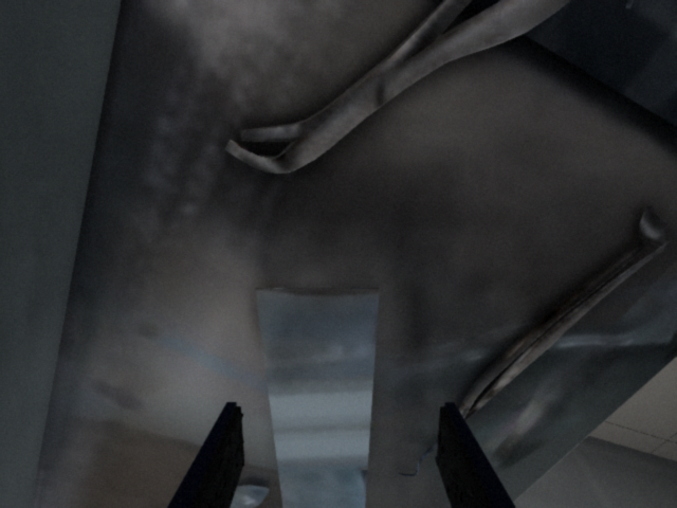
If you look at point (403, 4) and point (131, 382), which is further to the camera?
point (131, 382)

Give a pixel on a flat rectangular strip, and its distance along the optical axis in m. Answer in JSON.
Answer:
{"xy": [321, 366], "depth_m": 0.164}

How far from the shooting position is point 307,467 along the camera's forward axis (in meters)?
0.199

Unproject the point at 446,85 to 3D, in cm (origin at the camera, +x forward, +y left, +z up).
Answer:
(11.1, -3.3, 5.2)

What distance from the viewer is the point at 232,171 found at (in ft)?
0.404

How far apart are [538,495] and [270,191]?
1.510 metres

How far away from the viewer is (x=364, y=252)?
13.8cm

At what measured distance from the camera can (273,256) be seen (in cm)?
13.9

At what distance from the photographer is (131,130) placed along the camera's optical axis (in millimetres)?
117

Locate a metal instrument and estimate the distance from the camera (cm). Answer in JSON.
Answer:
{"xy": [468, 400], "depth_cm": 17.1}

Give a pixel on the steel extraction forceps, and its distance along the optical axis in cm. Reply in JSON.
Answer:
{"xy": [323, 134], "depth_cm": 10.8}

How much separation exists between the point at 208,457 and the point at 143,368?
0.246ft

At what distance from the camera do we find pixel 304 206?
0.424ft

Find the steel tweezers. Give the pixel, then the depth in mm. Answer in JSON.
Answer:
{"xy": [524, 360], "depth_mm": 158}

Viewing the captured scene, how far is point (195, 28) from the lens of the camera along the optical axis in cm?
10.4

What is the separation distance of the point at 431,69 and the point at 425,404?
148 mm

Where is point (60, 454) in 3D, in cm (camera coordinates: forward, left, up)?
(19.6, 15.0, -10.8)

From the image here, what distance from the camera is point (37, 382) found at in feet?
0.481

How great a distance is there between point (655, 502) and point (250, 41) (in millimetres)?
2035

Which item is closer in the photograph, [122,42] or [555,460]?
[122,42]

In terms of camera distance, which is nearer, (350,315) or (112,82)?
(112,82)
